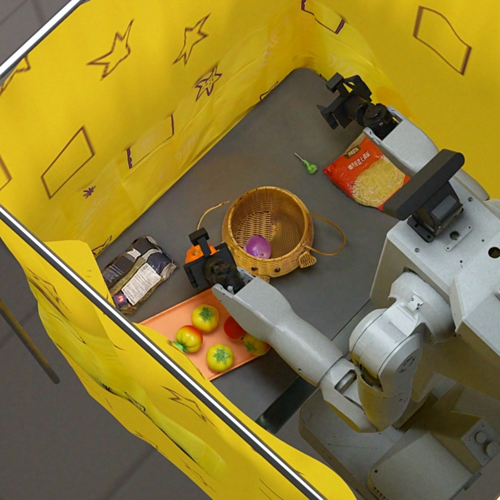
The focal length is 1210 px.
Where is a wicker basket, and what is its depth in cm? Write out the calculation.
Location: (282, 209)
Edges: (231, 205), (312, 264)
Size in pixels = √((312 - 231)² + (264 - 205)²) = 100 px
True size ≈ 26.1 cm
Depth = focal length × true size / size in pixels = 1210 × 26.1 / 100 = 315.8 cm
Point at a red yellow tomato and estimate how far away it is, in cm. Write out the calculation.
Location: (222, 353)
Edges: (209, 347), (229, 367)
Size in pixels = √((229 - 209)² + (367 - 347)²) = 28 px
True size ≈ 7.2 cm
Depth = focal length × true size / size in pixels = 1210 × 7.2 / 28 = 311.1 cm
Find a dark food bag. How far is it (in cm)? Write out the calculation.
Location: (135, 288)
Edges: (117, 256), (153, 291)
Size in pixels = √((153 - 117)² + (291 - 256)²) = 50 px
True size ≈ 13.3 cm
Depth = focal length × true size / size in pixels = 1210 × 13.3 / 50 = 321.9 cm
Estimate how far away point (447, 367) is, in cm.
260.6
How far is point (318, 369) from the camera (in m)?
2.730
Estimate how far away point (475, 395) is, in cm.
345.1
